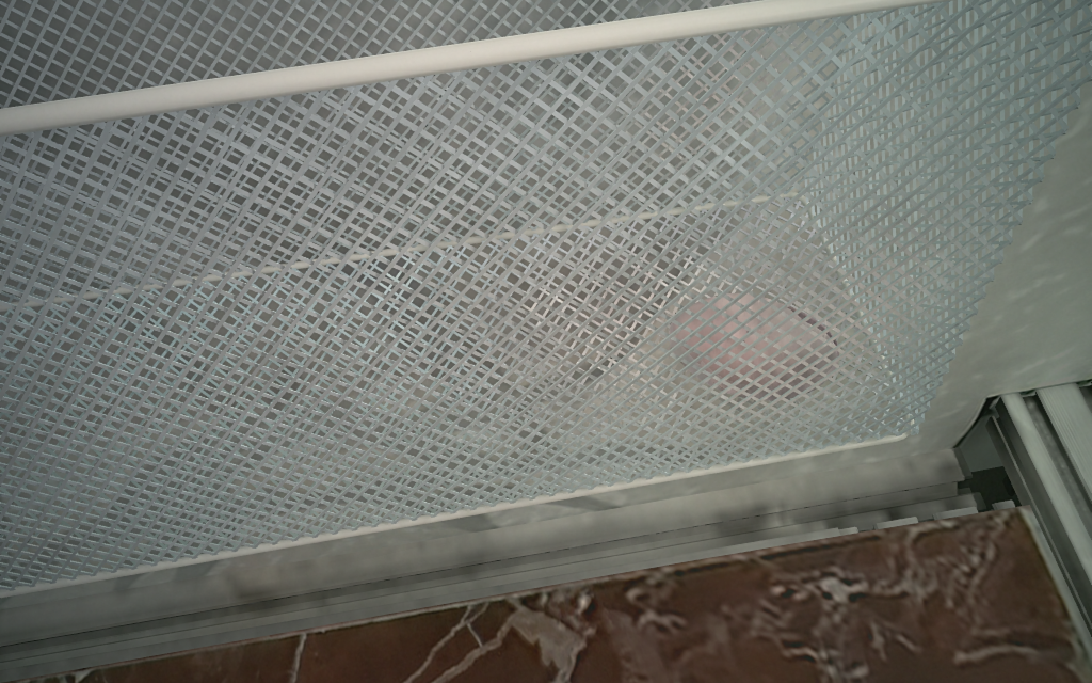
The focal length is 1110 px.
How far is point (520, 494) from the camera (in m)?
0.318
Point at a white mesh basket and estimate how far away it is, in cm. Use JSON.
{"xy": [172, 104], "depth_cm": 17.3}
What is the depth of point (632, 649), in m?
0.495
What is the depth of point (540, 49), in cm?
17.5
